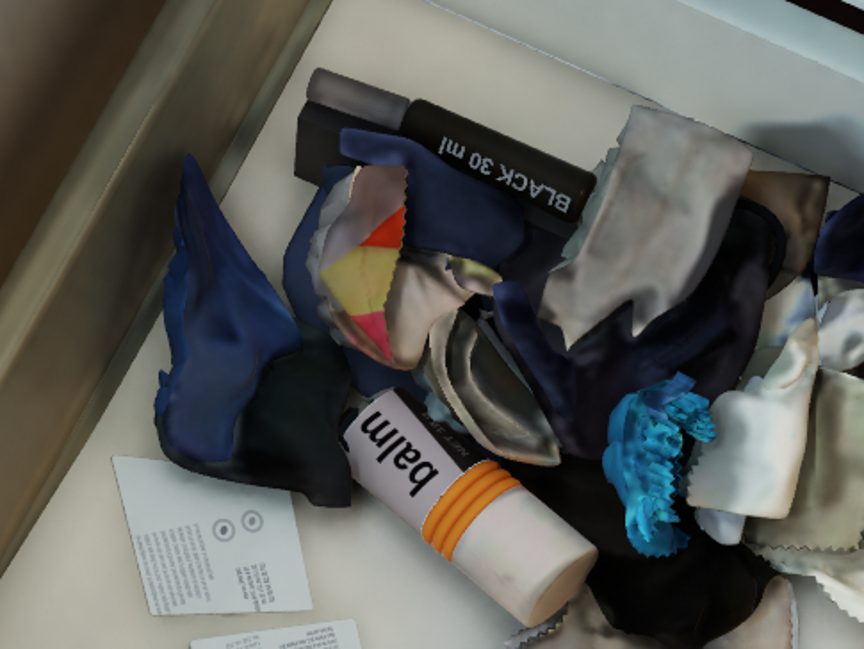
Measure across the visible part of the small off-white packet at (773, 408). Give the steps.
Physical size ≈ 7.3 cm
Edge pixels: (712, 536), (815, 323)
Size in pixels = √((815 - 712)² + (536 - 323)²) = 237 px
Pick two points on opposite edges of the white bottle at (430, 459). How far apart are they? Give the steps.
Physical size ≈ 3.2 cm
Edge pixels: (388, 507), (456, 431)
Size in pixels = √((456 - 388)² + (507 - 431)²) = 102 px
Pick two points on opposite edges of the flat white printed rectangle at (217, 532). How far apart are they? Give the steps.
Physical size ≈ 5.2 cm
Edge pixels: (130, 536), (297, 530)
Size in pixels = √((297 - 130)² + (536 - 530)²) = 167 px
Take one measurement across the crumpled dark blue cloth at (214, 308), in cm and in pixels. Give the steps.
Physical size ≈ 4.1 cm
Edge pixels: (162, 304), (292, 315)
Size in pixels = √((292 - 162)² + (315 - 304)²) = 130 px
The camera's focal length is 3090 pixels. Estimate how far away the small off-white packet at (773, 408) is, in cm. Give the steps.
Depth = focal length × physical size / size in pixels = 3090 × 7.3 / 237 = 95.2 cm
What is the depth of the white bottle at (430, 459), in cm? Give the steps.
Depth = focal length × physical size / size in pixels = 3090 × 3.2 / 102 = 96.9 cm
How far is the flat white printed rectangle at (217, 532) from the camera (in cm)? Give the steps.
Depth = focal length × physical size / size in pixels = 3090 × 5.2 / 167 = 96.2 cm
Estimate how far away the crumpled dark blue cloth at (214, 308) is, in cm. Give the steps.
Depth = focal length × physical size / size in pixels = 3090 × 4.1 / 130 = 97.5 cm
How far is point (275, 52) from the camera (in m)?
1.033
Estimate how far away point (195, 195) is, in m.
0.976
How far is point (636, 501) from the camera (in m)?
0.932
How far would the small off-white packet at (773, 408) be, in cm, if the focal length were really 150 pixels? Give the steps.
Depth = focal length × physical size / size in pixels = 150 × 7.3 / 237 = 4.6 cm
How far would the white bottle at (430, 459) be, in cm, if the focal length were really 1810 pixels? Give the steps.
Depth = focal length × physical size / size in pixels = 1810 × 3.2 / 102 = 56.8 cm
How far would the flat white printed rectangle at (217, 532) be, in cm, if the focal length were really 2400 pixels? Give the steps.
Depth = focal length × physical size / size in pixels = 2400 × 5.2 / 167 = 74.7 cm
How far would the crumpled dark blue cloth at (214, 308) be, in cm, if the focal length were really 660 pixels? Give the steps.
Depth = focal length × physical size / size in pixels = 660 × 4.1 / 130 = 20.8 cm
